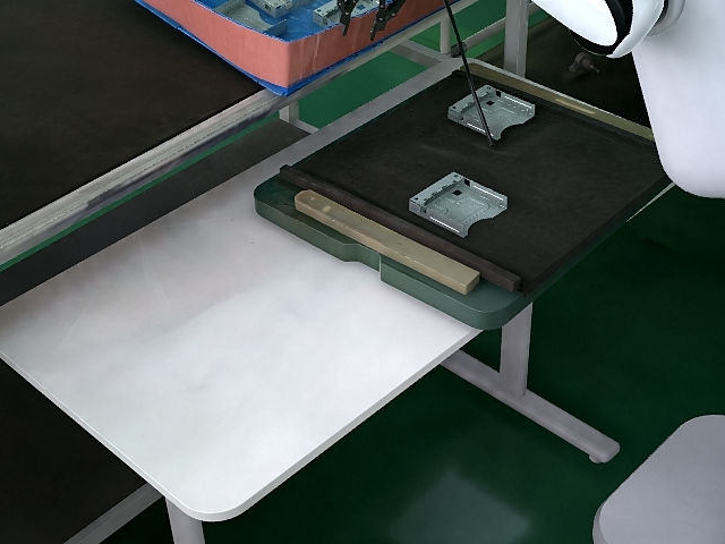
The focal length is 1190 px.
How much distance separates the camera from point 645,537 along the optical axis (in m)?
1.942

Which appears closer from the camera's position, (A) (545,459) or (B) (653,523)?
(B) (653,523)

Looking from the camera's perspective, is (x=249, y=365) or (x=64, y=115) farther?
(x=64, y=115)

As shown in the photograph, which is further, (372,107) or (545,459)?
(545,459)

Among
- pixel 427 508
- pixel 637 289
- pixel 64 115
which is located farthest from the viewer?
pixel 637 289

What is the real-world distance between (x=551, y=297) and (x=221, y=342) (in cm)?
140.1

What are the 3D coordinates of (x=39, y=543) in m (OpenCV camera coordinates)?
(-0.567, 0.476, 2.076)

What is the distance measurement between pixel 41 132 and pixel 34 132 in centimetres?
1.1

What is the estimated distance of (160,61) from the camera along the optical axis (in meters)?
2.039

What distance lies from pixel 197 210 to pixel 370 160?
318 millimetres

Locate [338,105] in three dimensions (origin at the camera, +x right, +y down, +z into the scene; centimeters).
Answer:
(-7.8, -53.1, 381.1)

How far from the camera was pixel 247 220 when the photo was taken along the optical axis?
6.761ft

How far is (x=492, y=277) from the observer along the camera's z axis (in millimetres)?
1826

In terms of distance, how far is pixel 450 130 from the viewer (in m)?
2.194

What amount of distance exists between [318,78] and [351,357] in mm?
518

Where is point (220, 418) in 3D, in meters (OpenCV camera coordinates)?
(-0.202, 0.208, 1.685)

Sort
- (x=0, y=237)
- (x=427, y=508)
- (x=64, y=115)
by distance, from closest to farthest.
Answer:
(x=0, y=237), (x=64, y=115), (x=427, y=508)

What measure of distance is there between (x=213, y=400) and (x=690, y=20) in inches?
32.55

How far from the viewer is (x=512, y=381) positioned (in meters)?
2.657

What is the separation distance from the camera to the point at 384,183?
6.694 ft

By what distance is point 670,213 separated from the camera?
10.812 feet

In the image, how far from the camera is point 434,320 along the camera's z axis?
1.839 metres

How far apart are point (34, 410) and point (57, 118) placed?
693 mm
